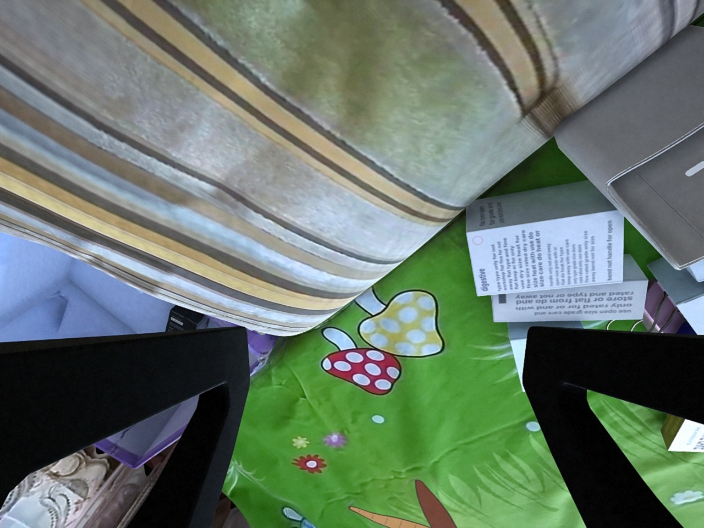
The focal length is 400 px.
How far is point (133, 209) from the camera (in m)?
0.17
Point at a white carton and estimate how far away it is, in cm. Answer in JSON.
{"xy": [550, 234], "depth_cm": 18.4}
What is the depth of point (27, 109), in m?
0.14
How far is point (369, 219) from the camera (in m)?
0.18
